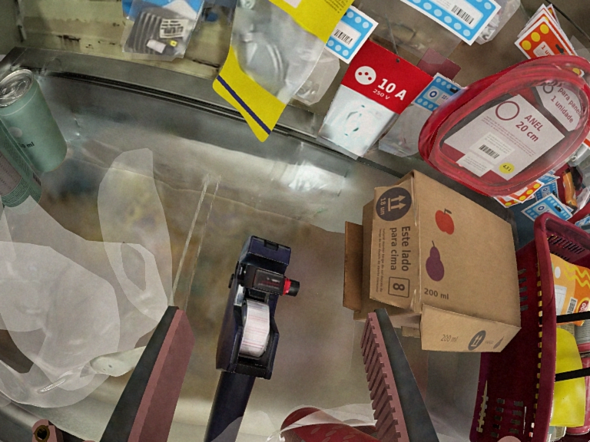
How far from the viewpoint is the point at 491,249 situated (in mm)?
334

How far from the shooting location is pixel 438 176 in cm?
52.9

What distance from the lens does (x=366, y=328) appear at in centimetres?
10.0

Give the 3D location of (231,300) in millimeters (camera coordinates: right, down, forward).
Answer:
(-63, 79, 271)

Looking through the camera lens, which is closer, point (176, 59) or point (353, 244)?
point (353, 244)

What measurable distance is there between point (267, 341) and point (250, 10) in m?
0.288

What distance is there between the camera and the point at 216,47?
399 millimetres

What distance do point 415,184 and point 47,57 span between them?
65.2 centimetres

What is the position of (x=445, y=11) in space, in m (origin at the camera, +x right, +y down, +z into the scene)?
(0.132, -0.183, 0.179)

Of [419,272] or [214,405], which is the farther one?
[419,272]

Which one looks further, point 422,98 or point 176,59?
point 176,59

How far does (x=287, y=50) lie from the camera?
0.722 ft

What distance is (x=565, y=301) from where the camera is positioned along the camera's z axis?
1.005ft

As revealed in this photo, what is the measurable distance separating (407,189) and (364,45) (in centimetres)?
17.2

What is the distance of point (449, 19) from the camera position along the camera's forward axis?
0.605 ft

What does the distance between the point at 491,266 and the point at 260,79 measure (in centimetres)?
36.6

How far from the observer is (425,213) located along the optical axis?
0.997ft
